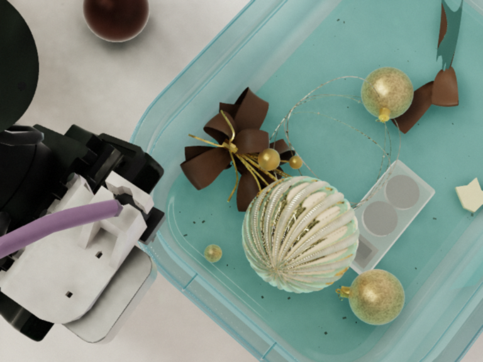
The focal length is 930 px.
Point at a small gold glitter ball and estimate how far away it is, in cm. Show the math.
Location: (375, 303)
Endpoints: (359, 274), (390, 321)
Span in the image = √((390 − 359)² + (321 − 274)²) = 56 px
True span ≈ 3.8 cm
Distance = focal length × true span / span in the image = 930 × 3.8 / 56 = 63.1 cm
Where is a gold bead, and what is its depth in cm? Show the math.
Location: (209, 253)
Endpoints: (203, 253), (222, 253)
Span in the image = 222 − 203 = 19 px
True span ≈ 1.3 cm
Distance = focal length × true span / span in the image = 930 × 1.3 / 19 = 63.6 cm
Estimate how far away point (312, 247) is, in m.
0.593
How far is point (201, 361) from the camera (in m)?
0.640
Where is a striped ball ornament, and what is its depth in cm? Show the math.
Location: (314, 256)
Endpoints: (243, 220), (357, 248)
Span in the image = √((357 − 243)² + (248 − 220)²) = 117 px
True span ≈ 7.8 cm
Distance = focal length × true span / span in the image = 930 × 7.8 / 117 = 62.0 cm
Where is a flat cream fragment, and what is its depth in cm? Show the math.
Location: (470, 196)
Endpoints: (466, 185), (477, 209)
Span in the image = √((477 − 466)² + (209 − 185)²) = 26 px
True span ≈ 2.0 cm
Distance = focal length × true span / span in the image = 930 × 2.0 / 26 = 71.5 cm
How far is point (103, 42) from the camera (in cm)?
69.4
